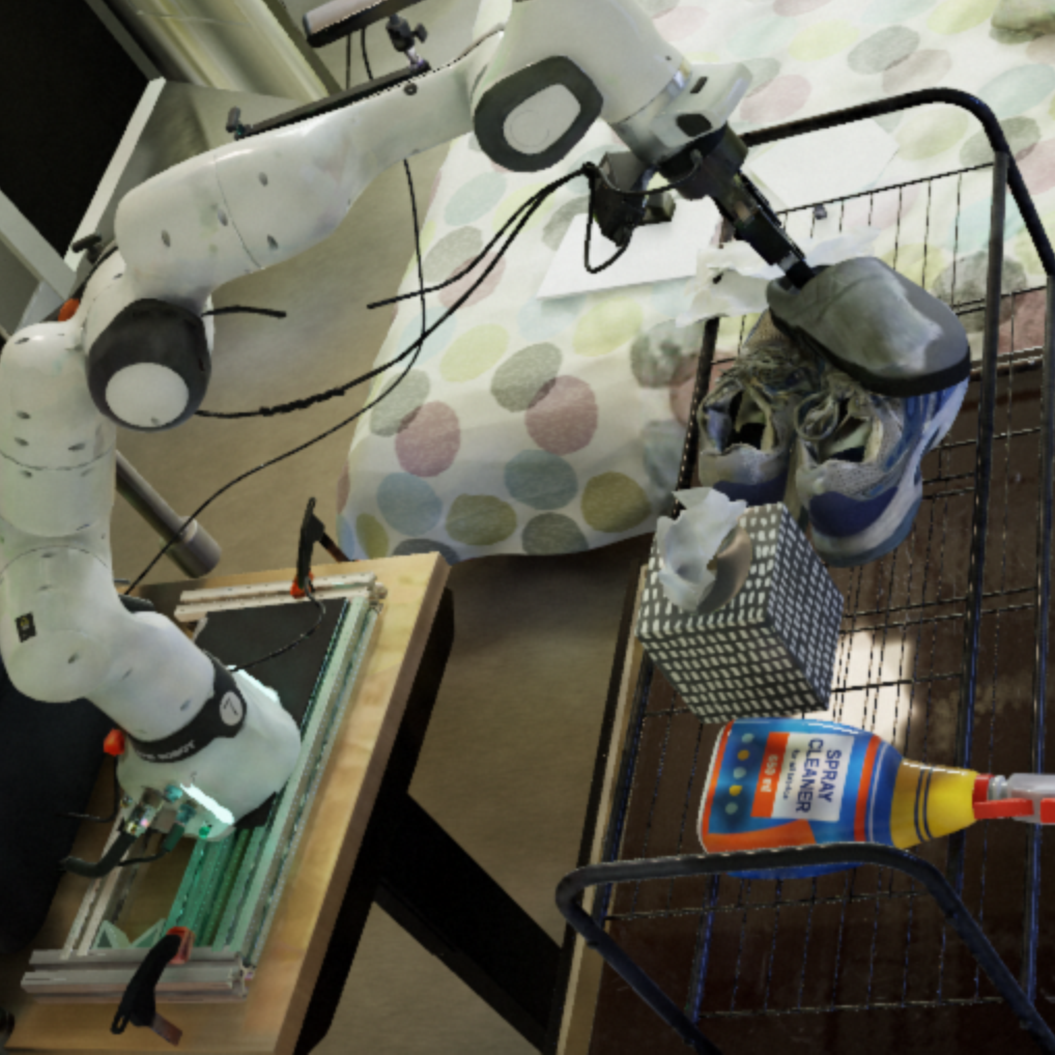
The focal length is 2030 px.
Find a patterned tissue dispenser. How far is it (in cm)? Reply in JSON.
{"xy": [726, 587], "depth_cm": 155.0}
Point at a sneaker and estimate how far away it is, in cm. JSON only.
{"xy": [844, 444], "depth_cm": 168.3}
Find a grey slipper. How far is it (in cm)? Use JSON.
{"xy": [881, 355], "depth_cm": 164.7}
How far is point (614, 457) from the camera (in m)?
3.096
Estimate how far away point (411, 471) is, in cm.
323.6
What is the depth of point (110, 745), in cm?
209.8
